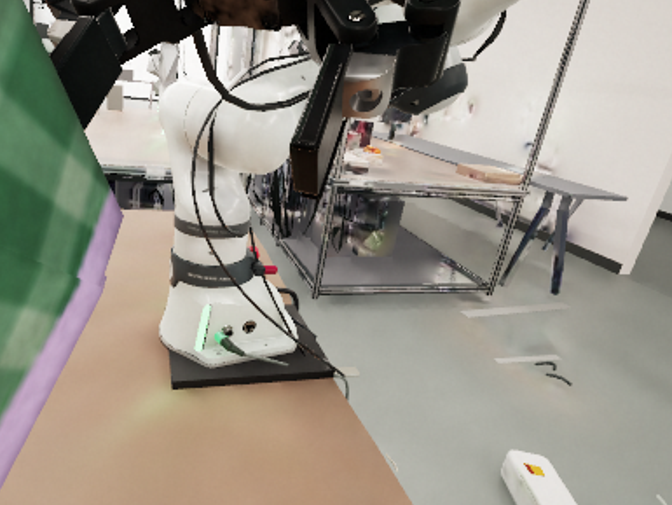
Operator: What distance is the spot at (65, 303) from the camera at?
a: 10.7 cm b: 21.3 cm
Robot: a
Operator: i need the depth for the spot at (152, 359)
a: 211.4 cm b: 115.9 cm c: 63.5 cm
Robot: c
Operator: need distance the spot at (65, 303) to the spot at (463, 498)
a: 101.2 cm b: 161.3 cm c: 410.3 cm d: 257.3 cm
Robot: b
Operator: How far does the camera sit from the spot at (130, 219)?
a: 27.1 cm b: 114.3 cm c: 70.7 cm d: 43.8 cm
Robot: b
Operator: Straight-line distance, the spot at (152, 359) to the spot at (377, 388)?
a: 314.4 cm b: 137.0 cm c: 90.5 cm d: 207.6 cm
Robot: b
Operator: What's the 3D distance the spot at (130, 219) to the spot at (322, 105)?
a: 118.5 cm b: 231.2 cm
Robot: a
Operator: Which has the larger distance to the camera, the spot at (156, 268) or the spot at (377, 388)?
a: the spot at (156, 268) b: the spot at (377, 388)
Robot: b
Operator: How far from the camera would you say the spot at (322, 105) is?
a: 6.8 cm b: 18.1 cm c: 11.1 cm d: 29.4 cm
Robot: c
